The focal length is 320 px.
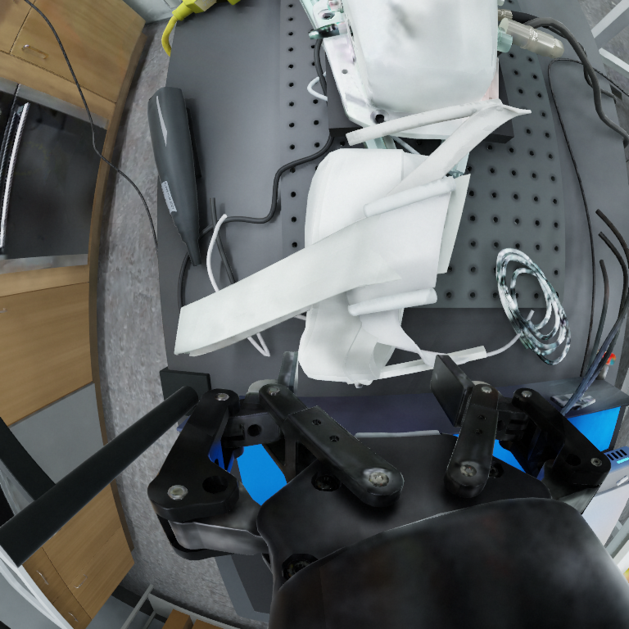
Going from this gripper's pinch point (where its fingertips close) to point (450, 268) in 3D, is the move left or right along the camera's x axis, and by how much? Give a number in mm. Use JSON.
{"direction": "right", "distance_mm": 107}

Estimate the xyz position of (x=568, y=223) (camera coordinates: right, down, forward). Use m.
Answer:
(0.285, -0.102, 0.271)

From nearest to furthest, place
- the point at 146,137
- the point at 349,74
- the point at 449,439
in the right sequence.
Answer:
the point at 449,439 < the point at 349,74 < the point at 146,137

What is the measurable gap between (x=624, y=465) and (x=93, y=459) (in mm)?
492

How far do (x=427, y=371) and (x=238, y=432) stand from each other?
0.862 ft

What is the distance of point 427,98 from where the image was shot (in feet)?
0.649

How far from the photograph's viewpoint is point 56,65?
591 mm

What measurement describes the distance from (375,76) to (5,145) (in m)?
1.068

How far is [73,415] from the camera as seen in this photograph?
1.056 m

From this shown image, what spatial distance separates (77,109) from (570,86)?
134.9 cm

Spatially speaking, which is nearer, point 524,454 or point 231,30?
point 524,454

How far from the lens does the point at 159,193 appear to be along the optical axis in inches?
13.28

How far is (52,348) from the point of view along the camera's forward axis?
94.3cm

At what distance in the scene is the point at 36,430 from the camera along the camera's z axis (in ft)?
2.762

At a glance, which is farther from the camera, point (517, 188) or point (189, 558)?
point (517, 188)

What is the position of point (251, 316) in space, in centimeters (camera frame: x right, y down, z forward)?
(-4.4, 0.1, 22.1)

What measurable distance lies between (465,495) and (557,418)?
0.060 metres

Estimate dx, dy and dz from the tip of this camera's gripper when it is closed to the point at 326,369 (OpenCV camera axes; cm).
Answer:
(-1.9, 1.3, 5.7)

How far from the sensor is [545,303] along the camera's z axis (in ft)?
0.921

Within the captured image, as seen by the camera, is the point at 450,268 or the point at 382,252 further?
the point at 450,268

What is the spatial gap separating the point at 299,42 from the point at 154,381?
135.7 centimetres

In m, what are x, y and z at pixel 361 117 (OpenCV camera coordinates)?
(0.039, -0.165, 0.233)

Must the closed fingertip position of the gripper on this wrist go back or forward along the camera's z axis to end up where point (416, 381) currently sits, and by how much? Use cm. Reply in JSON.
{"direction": "forward", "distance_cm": 15.8}

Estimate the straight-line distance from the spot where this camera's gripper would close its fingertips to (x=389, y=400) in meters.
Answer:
0.170

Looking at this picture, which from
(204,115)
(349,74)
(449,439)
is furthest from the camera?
(204,115)

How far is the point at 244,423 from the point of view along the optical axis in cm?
11.2

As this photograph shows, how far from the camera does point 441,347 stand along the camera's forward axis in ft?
1.051
